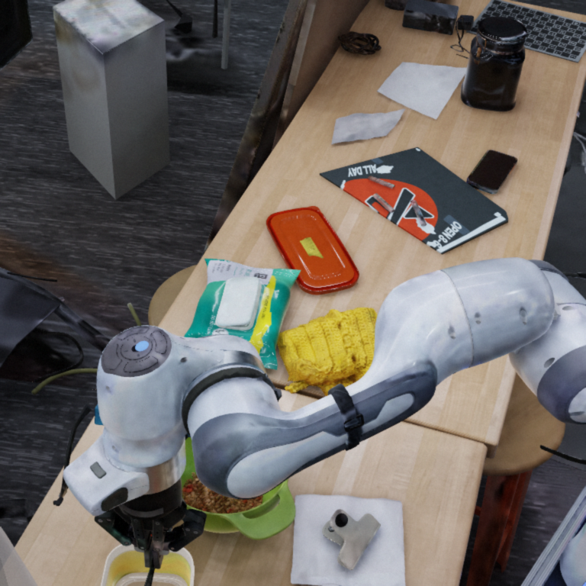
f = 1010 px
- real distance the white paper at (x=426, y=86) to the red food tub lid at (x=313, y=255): 0.69 m
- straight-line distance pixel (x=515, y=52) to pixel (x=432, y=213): 0.48 m
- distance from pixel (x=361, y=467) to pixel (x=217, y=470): 0.60 m
